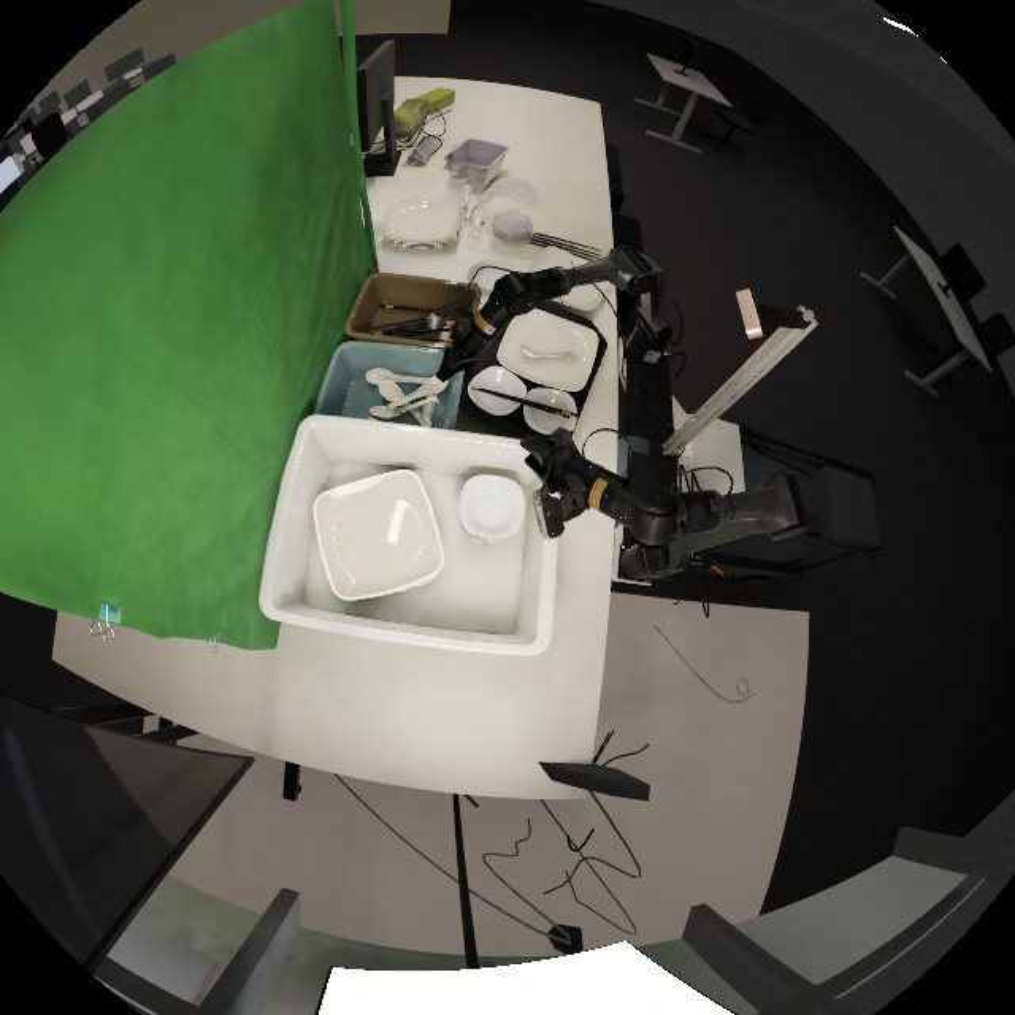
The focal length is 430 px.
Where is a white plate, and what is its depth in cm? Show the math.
Pixel: (541, 371)
Endpoints: (504, 333), (592, 366)
Apparent size = sqrt((592 - 504)**2 + (366 - 333)**2) = 94 px
Real size ~ 24.2 cm
Depth = focal length * real size / apparent size = 430 * 24.2 / 94 = 110.7 cm
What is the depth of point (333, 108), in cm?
51.6
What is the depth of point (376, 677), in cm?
78.3
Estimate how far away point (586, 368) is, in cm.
105.1
